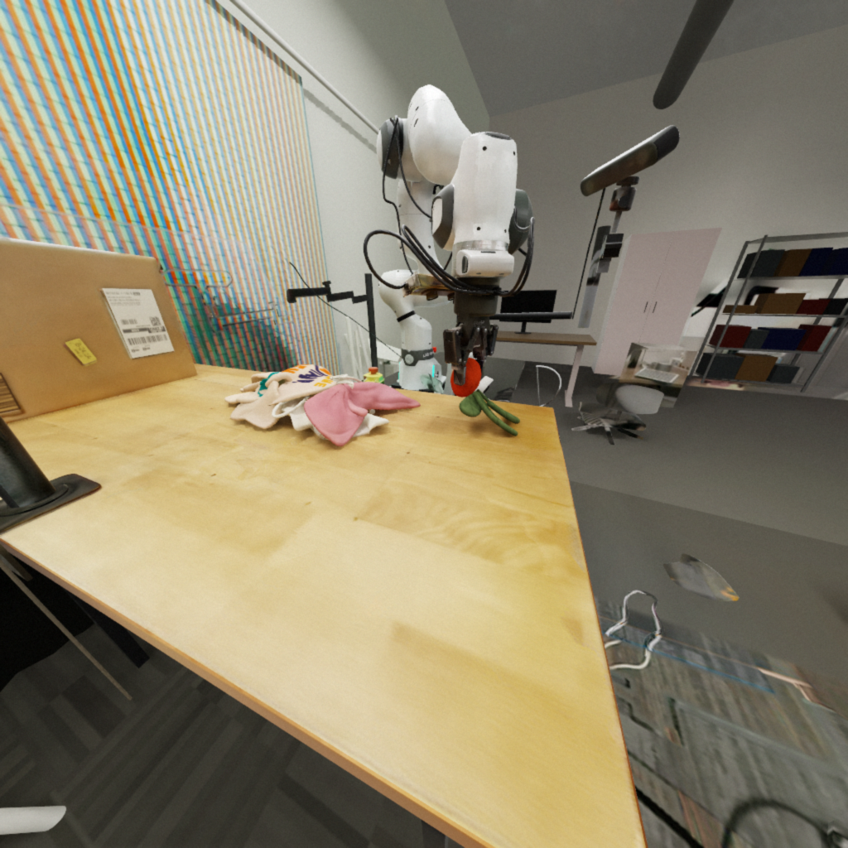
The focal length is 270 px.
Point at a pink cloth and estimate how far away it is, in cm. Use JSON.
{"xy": [340, 411], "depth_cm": 45.4}
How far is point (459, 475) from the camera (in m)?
0.37
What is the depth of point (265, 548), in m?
0.26
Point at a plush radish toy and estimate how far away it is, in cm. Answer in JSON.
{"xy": [475, 407], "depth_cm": 47.2}
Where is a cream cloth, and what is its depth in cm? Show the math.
Pixel: (300, 381)
Edges: (233, 419), (317, 365)
Span in pixels = sqrt((317 - 233)^2 + (419 - 365)^2) = 100 px
True span ≈ 18.8 cm
Depth = focal length * true span / span in pixels = 270 * 18.8 / 100 = 50.8 cm
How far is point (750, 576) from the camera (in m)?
1.16
